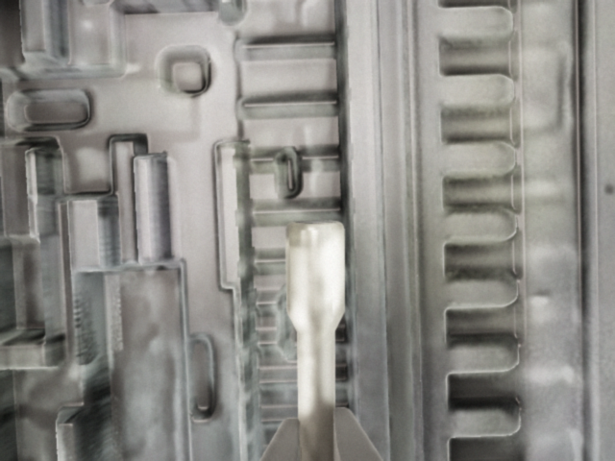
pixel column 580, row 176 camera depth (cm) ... 17
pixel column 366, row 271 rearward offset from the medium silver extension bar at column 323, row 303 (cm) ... 6
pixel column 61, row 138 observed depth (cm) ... 17
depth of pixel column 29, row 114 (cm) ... 17
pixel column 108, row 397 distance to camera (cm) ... 18
